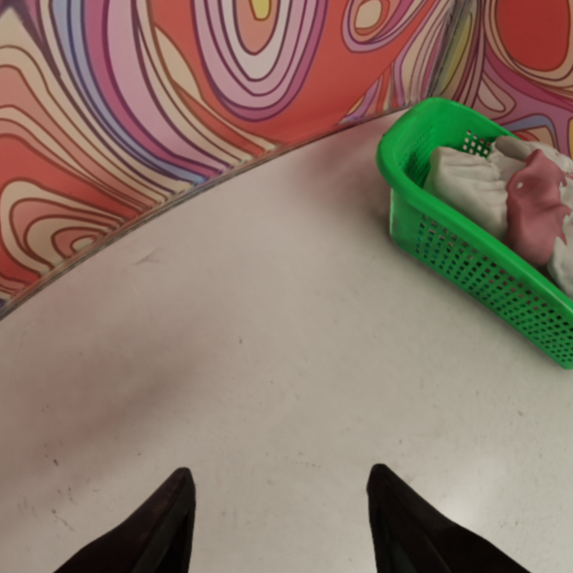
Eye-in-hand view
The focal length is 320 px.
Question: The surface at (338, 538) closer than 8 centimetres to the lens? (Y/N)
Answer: N

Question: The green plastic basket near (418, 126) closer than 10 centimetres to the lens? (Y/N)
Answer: N

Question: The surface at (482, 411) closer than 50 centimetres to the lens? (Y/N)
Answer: Y

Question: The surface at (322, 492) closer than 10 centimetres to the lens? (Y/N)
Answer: N

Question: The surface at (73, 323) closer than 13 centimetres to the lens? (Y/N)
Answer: N

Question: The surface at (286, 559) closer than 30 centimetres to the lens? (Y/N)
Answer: Y

